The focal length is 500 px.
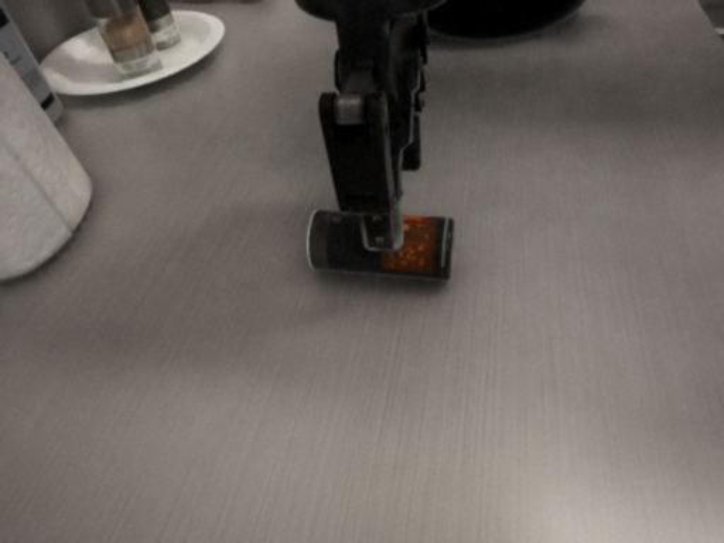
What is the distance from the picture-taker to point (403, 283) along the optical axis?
12.96 inches

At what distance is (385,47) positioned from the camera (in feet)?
0.655

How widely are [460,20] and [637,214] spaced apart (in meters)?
0.307

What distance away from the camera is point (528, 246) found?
1.113 feet

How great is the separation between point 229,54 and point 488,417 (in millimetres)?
545

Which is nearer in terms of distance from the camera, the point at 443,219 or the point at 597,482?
the point at 597,482

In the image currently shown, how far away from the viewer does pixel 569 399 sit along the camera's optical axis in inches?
10.30

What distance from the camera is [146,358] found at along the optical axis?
311mm

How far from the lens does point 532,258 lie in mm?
332

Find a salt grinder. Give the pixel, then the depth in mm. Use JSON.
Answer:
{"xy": [129, 40], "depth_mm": 555}

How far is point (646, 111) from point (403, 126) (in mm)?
313

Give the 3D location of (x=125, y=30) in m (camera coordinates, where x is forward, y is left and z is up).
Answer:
(0.548, 0.259, 0.263)

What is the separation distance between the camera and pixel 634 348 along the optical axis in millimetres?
278

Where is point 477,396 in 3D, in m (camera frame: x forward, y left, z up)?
(0.268, -0.062, -0.067)

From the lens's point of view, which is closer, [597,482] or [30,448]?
[597,482]

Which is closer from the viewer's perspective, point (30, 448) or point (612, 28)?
point (30, 448)

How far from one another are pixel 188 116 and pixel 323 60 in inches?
6.60

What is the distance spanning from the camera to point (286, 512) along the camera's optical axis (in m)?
0.239
